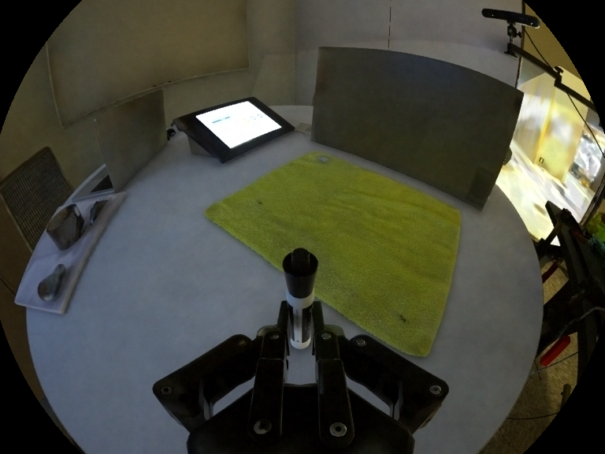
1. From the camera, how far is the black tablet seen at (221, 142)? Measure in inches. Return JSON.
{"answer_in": 19}
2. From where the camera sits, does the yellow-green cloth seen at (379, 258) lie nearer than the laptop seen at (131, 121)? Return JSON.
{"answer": true}
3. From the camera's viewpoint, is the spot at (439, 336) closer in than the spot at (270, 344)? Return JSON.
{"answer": false}
